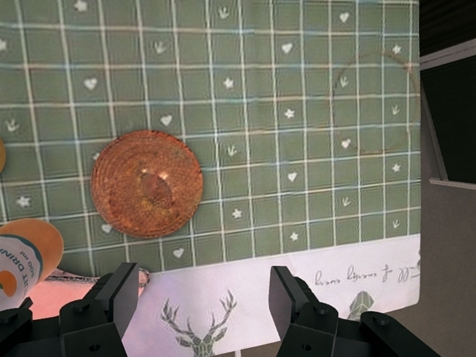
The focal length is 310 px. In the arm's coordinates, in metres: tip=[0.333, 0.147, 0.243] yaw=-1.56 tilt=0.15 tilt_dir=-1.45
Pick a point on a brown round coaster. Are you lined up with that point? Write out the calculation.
Brown round coaster: pixel (139, 190)
Spot straight below the gripper: (175, 190)
Offset right in the picture: about -0.049 m
Offset up in the picture: about -0.001 m
Picture right, in the arm's axes = (cos(yaw), sin(yaw)) = (cos(-1.56), sin(-1.56)) = (0.011, -1.000)
Picture up, in the arm's axes = (-sin(yaw), cos(yaw)) = (1.000, 0.011)
Move = offset right * picture right + offset up * picture up = -0.049 * (0.011, -1.000) + (-0.001) * (1.000, 0.011) = (-0.002, 0.049) m
Goal = tip + move = (0.333, 0.147) + (-0.002, 0.049) = (0.331, 0.196) m
Distance to move = sqrt((-0.002)^2 + 0.049^2) = 0.049 m
Lined up (within 0.02 m)? 0.049 >= 0.02, so no
